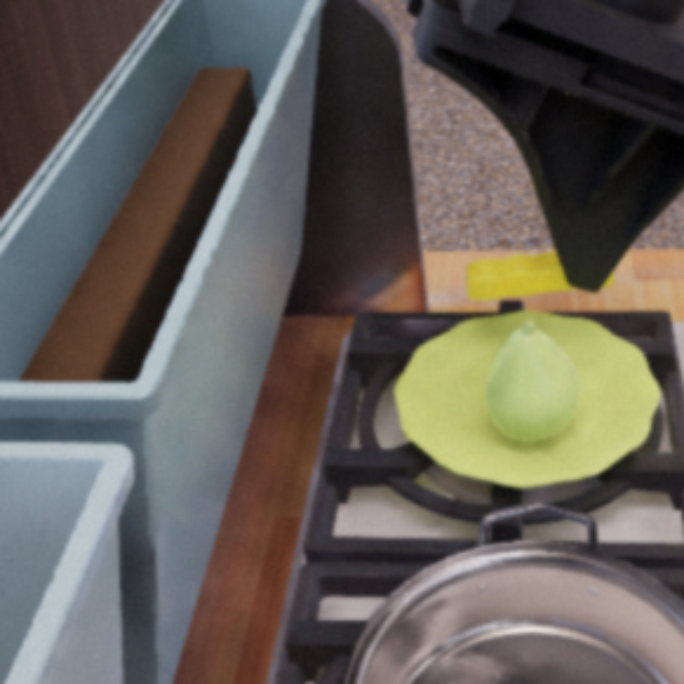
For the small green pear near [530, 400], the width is 3.4 cm.
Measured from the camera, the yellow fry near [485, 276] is 38.7 cm away.
